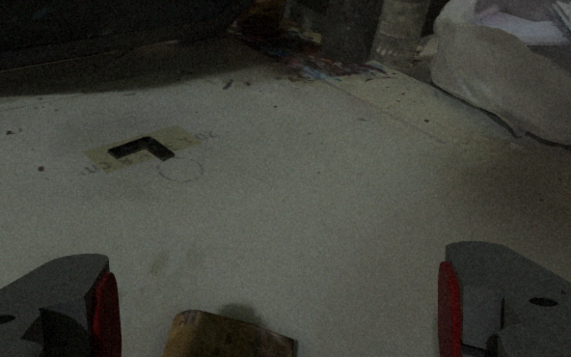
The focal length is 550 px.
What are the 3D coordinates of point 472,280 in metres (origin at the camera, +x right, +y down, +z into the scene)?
(0.048, 0.026, 0.142)

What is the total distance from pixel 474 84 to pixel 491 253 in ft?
1.727

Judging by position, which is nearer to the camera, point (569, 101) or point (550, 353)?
point (550, 353)

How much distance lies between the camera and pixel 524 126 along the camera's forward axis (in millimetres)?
639

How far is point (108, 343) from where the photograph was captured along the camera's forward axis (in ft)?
0.502

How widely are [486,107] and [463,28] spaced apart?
10.5cm

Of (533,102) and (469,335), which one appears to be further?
(533,102)

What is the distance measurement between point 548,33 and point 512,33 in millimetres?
42

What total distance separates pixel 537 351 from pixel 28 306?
0.114 m

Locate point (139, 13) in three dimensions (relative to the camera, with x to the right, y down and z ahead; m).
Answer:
(-0.153, -0.173, 0.579)

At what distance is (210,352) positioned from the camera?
0.296 meters

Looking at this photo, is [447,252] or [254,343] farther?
[254,343]

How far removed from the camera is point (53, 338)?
13.5cm

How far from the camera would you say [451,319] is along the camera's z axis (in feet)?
0.469

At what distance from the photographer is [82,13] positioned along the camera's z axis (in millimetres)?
526

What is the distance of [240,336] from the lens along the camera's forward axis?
0.311m

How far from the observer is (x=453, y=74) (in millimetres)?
696

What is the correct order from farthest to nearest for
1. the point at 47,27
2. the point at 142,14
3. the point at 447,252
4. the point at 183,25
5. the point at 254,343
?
the point at 183,25
the point at 142,14
the point at 47,27
the point at 254,343
the point at 447,252

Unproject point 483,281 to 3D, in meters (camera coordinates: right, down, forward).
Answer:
(0.051, 0.026, 0.141)

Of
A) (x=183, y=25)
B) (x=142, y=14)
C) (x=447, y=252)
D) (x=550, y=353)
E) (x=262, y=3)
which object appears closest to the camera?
(x=550, y=353)

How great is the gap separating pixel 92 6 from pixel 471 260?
47.1 cm

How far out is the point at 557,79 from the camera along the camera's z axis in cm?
62.7

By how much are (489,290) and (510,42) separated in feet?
1.939
